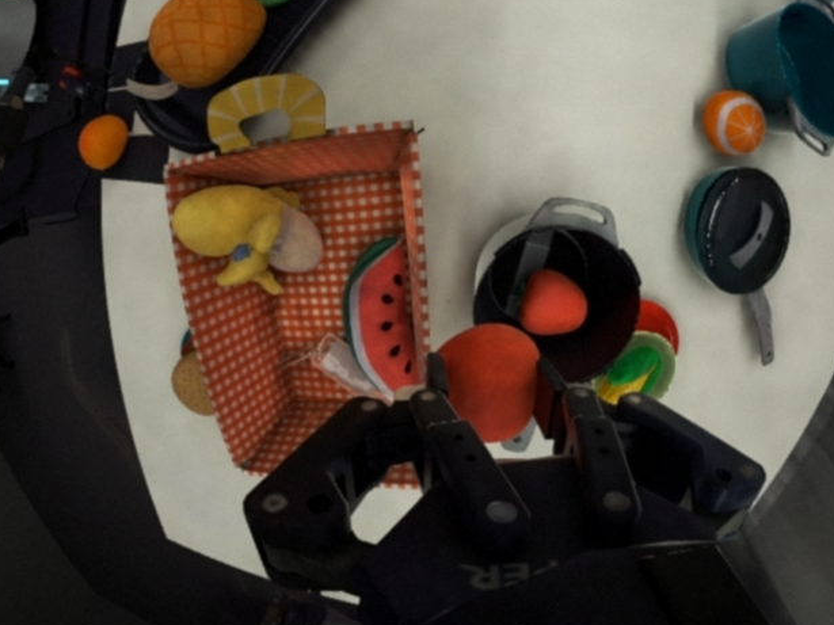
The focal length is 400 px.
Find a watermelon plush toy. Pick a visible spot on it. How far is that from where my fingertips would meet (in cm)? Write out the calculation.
Where the fingertips would meet: at (483, 369), depth: about 17.3 cm
Watermelon plush toy: at (380, 271), depth: about 28.6 cm
Forward = object depth - fingertip depth = 28.6 - 17.3 = 11.3 cm
Right of the fingertips: about -5.5 cm
Down from the fingertips: about -5.9 cm
Distance = sqrt(forward^2 + right^2 + down^2) = sqrt(11.3^2 + (-5.5)^2 + (-5.9)^2) = 13.9 cm
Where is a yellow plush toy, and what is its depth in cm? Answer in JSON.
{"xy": [280, 239], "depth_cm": 25.9}
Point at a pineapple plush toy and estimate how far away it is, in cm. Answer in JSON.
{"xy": [206, 33], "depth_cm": 20.9}
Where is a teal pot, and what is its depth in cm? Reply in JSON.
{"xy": [773, 56], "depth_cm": 16.2}
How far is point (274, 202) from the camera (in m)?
0.248
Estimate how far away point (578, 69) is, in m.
0.258
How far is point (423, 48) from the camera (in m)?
0.266
